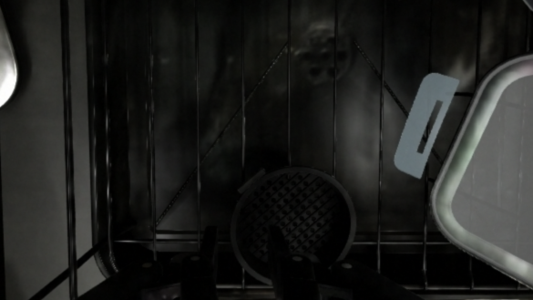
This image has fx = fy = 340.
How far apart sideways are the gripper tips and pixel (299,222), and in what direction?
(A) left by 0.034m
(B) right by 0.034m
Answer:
(B) right by 0.034m
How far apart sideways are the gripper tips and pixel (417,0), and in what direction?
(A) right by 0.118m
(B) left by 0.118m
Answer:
(A) right by 0.118m
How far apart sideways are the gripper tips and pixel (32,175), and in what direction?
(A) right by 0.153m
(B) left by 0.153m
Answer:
(B) left by 0.153m
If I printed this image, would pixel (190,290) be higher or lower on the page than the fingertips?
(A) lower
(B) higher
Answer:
(A) lower
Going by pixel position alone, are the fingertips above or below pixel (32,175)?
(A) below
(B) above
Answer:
(A) below
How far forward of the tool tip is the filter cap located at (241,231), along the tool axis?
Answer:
0.017m
